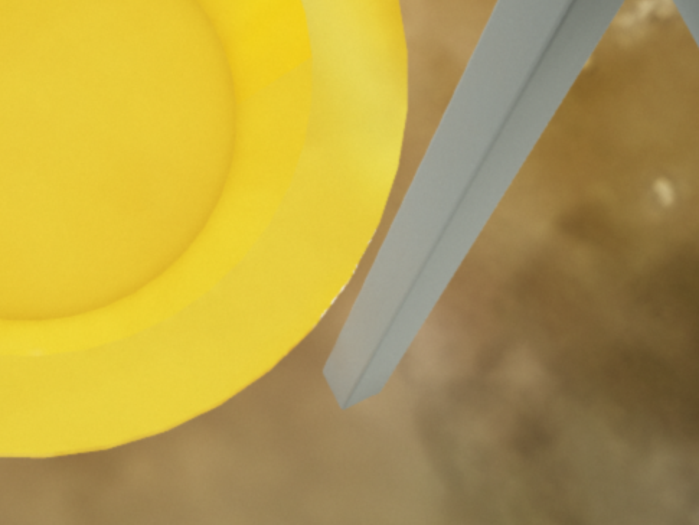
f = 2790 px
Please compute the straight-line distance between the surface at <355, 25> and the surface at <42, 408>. 0.9 feet.
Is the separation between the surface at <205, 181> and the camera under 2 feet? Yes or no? No.
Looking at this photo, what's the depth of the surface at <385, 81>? 4.8 feet.
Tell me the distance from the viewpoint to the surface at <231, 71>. 5.1 feet.
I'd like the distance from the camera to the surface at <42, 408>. 4.6 feet.
